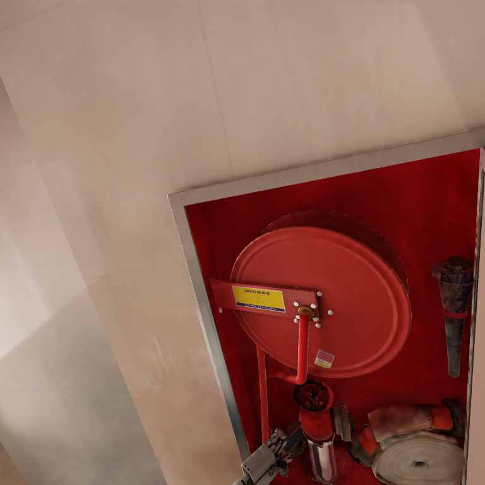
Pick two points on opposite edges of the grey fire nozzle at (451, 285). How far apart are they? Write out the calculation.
True size: about 14.0 cm
Endpoints: (450, 311), (453, 255)
Size in the image = sqrt((453 - 450)^2 + (311 - 255)^2) = 56 px
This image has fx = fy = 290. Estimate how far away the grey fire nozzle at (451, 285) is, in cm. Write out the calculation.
Depth = focal length * true size / size in the image = 290 * 14.0 / 56 = 72.5 cm
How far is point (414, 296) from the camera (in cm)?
88.1
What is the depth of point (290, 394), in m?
1.099
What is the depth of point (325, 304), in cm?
69.5
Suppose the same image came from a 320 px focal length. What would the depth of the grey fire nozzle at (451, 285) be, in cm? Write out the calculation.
Depth = focal length * true size / size in the image = 320 * 14.0 / 56 = 80.0 cm
